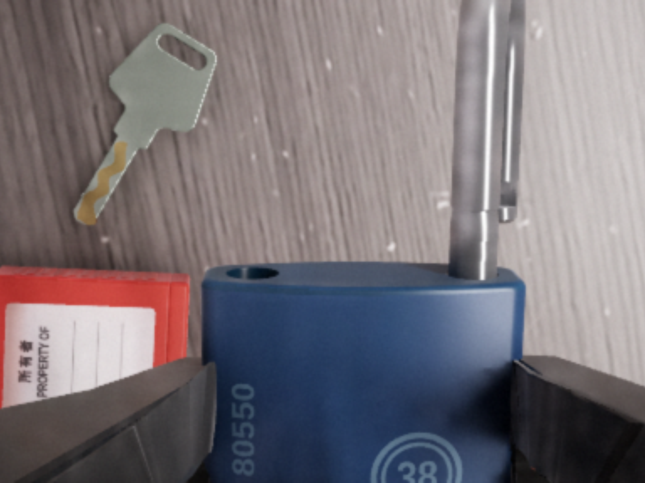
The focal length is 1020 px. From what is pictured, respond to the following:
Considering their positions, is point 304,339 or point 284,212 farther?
point 284,212

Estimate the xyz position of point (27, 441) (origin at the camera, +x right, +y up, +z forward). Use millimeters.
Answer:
(-20, -14, 71)

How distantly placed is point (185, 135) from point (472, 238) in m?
0.15

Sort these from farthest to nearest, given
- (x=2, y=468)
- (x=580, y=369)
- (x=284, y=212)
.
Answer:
(x=284, y=212) → (x=580, y=369) → (x=2, y=468)

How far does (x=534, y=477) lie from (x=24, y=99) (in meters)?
0.17

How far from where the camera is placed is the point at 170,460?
9.5cm

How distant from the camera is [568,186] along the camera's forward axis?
0.869ft

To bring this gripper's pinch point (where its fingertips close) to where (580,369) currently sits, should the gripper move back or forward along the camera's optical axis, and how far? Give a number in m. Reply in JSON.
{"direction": "back", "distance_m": 0.021}

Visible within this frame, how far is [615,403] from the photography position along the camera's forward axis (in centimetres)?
8.5

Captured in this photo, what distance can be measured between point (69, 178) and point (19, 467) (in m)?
0.19

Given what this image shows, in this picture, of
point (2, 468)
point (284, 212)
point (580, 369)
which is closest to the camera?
point (2, 468)

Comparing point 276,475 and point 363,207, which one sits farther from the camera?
point 363,207

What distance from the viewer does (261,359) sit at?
11.5 centimetres

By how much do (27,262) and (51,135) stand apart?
1.24 inches

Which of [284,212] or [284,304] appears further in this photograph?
[284,212]

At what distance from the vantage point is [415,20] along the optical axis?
10.10 inches

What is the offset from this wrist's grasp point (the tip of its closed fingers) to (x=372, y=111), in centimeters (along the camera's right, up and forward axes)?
(0.8, 5.4, 12.7)

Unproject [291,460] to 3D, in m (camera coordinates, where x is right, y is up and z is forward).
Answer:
(-0.004, -0.025, 0.117)

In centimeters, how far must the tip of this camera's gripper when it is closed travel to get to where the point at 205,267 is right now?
13.1

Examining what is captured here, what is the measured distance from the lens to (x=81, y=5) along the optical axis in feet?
0.81

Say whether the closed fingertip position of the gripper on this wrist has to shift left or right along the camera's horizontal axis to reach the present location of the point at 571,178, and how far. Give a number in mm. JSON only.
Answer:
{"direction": "right", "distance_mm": 61}

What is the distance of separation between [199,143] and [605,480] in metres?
0.19

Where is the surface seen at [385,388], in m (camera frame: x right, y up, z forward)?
(0.007, -0.017, 0.115)

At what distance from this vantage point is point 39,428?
2.99 inches

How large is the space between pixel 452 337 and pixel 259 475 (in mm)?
27

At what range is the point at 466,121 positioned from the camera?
0.11 meters

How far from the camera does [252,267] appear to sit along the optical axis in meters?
0.12
